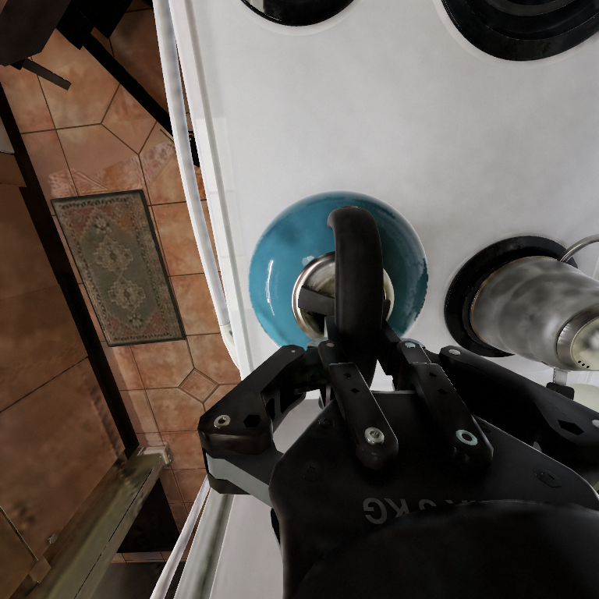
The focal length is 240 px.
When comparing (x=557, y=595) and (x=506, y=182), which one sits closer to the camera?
(x=557, y=595)

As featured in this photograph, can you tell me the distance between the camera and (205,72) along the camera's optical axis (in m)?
0.28

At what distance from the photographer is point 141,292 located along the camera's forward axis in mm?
1293

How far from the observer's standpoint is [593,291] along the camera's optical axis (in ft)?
0.82

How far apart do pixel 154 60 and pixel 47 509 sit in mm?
1972

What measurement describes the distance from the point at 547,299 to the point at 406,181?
213 millimetres

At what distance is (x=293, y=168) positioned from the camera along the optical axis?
310 mm

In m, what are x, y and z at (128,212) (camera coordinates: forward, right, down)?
(1.166, -0.833, -0.423)

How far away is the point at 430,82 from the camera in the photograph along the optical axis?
11.01 inches

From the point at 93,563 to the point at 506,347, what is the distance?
1.83 m

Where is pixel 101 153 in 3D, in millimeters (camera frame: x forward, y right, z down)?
(1093, -901, -667)

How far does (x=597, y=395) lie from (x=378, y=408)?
0.77m

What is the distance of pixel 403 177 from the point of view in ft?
1.02

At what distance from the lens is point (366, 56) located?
27.3cm

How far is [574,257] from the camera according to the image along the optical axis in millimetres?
340

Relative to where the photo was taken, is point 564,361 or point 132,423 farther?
point 132,423

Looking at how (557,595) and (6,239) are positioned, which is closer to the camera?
(557,595)

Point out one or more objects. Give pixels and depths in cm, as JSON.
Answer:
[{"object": "silver gooseneck kettle", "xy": [538, 301], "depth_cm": 27.5}, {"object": "oven door handle", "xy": [195, 208], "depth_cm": 38.8}, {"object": "blue kettle", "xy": [369, 231], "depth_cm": 14.8}, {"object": "cabinet door", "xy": [69, 425], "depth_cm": 117.2}, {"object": "mat", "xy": [125, 238], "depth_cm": 120.5}]
